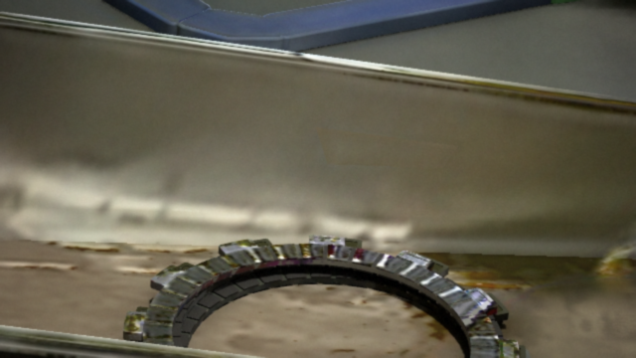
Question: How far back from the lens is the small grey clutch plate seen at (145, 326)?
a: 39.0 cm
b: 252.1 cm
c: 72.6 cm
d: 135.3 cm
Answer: c

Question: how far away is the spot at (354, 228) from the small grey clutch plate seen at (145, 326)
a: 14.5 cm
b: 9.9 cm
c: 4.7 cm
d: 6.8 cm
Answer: b

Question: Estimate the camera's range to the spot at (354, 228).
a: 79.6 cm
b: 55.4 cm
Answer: a

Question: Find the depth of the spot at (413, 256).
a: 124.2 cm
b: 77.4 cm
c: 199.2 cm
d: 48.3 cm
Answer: b

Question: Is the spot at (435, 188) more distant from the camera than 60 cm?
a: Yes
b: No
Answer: a

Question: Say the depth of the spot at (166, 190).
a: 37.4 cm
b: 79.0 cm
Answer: b

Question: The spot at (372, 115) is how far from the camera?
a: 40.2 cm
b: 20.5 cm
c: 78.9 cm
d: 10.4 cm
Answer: c

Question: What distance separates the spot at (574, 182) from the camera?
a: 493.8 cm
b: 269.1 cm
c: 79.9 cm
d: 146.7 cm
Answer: c

